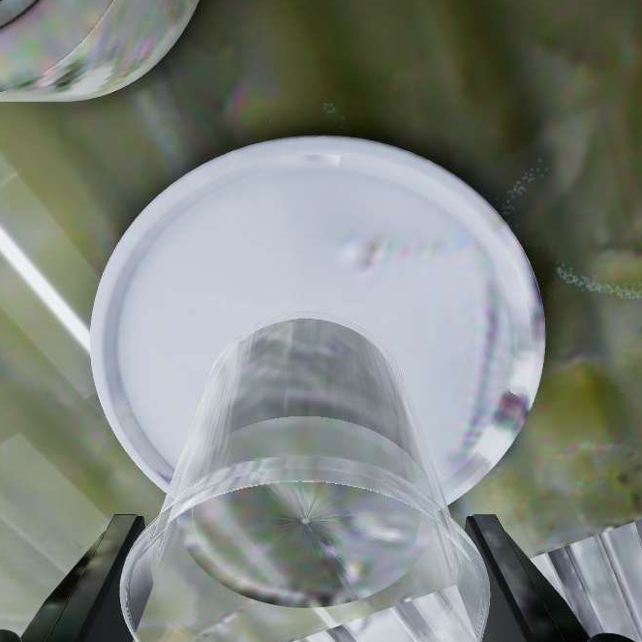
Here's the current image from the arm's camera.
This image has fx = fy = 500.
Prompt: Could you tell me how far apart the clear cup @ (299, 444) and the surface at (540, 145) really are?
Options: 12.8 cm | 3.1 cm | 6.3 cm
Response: 12.8 cm

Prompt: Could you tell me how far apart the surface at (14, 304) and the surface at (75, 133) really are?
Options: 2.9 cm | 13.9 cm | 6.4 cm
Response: 6.4 cm

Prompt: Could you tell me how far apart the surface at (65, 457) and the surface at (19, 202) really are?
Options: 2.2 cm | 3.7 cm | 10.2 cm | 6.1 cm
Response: 10.2 cm

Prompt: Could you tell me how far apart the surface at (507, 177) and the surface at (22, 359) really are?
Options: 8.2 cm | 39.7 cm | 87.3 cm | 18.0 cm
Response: 18.0 cm

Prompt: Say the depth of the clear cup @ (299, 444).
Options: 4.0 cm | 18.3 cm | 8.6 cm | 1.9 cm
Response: 8.6 cm

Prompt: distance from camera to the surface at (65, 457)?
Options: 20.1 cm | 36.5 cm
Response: 20.1 cm

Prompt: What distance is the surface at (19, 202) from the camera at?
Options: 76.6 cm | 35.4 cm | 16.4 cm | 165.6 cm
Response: 16.4 cm

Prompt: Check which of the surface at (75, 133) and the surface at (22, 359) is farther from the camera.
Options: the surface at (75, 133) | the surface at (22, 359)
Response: the surface at (22, 359)

